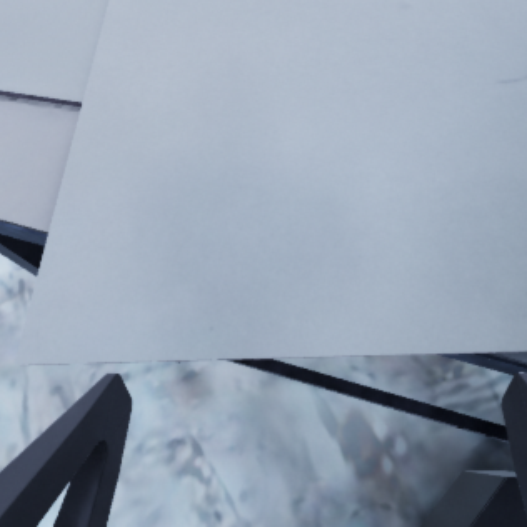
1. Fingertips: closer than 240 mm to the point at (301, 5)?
nope
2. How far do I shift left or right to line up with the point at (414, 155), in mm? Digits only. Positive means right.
84
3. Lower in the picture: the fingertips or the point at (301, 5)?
the fingertips
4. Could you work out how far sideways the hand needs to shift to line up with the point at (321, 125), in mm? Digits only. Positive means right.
8
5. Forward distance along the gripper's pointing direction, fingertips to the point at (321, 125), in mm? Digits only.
281
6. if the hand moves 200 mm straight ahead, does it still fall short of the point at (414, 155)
yep
